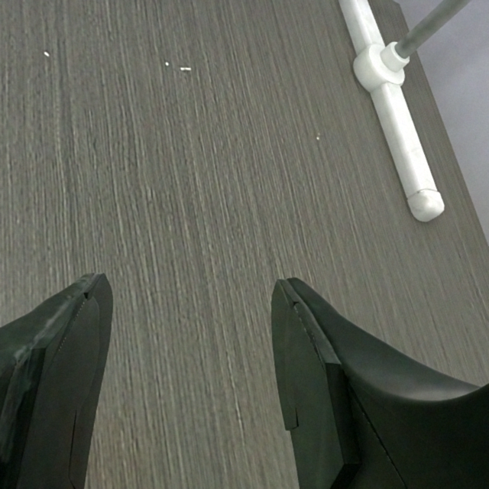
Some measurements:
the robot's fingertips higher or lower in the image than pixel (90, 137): lower
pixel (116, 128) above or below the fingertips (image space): above
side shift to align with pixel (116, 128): left by 8 cm
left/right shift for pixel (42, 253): left by 11 cm
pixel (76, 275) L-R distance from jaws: left by 9 cm
